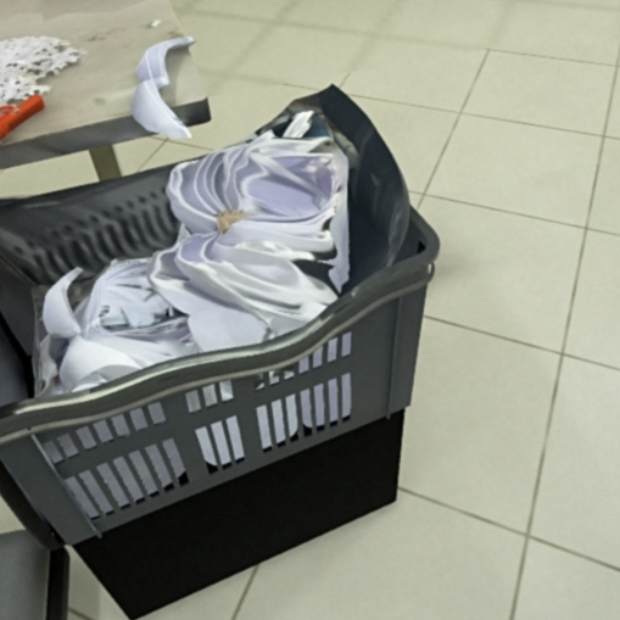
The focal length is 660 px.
Prompt: What's the distance to point (4, 447) from the camera position?
Response: 65.3 cm

Prompt: Range to the dark grey plastic basket at (385, 336)?
Response: 79.1 cm

Prompt: What's the 3D distance point (396, 271) to the dark grey plastic basket at (385, 336)?
Response: 11.9 cm

